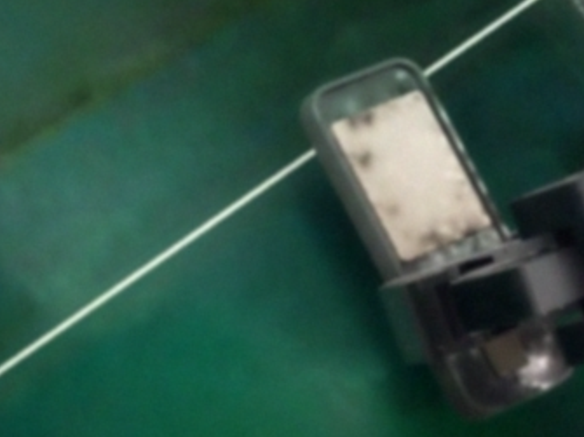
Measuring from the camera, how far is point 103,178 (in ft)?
5.01

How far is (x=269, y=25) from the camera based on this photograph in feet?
5.18

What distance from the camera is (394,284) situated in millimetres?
1494

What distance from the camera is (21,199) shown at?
4.951ft

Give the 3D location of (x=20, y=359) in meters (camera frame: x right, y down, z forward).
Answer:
(-0.086, 0.044, 1.486)

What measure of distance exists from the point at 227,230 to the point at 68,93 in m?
0.07

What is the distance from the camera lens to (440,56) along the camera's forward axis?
1608mm

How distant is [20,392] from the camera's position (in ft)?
4.86

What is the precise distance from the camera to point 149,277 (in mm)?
1520

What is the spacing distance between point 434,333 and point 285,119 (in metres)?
0.13

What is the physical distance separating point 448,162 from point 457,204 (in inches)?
0.58

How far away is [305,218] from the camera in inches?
61.30

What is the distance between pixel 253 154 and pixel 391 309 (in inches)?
3.36

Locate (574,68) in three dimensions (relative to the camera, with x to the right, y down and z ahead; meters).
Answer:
(0.098, -0.052, 1.633)
